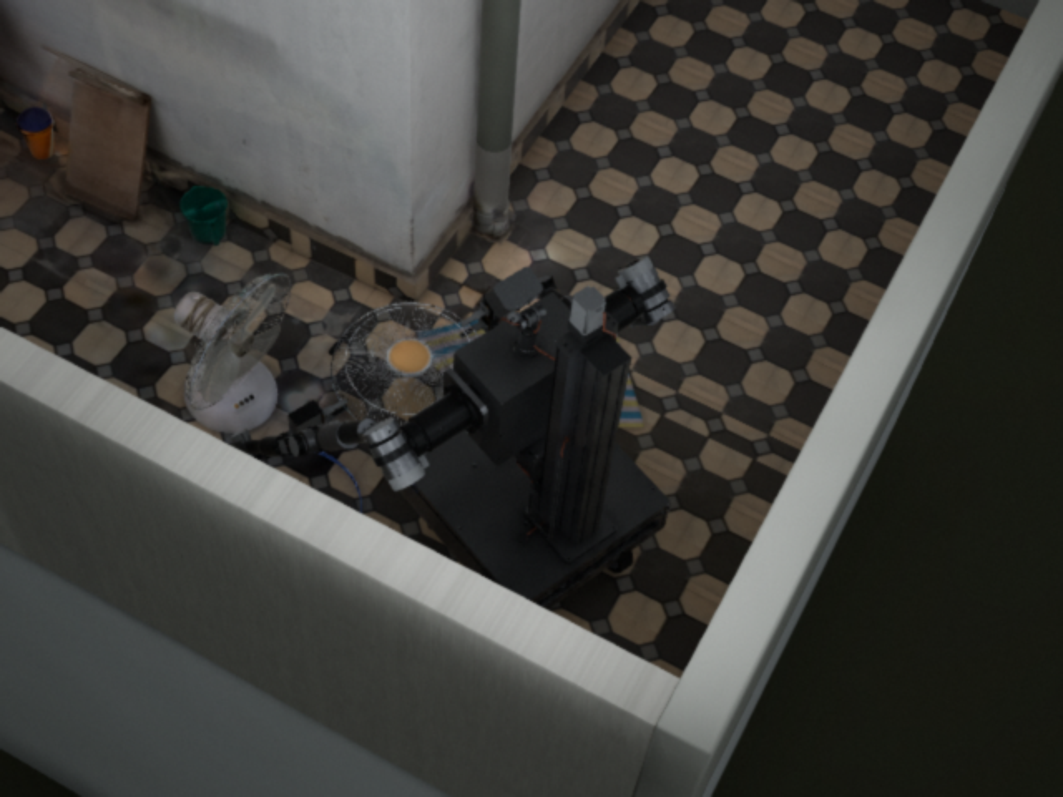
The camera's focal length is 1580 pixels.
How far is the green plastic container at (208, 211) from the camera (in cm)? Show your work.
Actual size ~ 18.4 cm
Edge pixels: (203, 185), (203, 245)
Apparent size = 245 - 185 = 60 px
Depth = focal length * actual size / apparent size = 1580 * 18.4 / 60 = 484.5 cm
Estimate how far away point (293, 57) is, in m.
4.261
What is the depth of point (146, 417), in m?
3.643
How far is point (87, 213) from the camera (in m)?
5.001
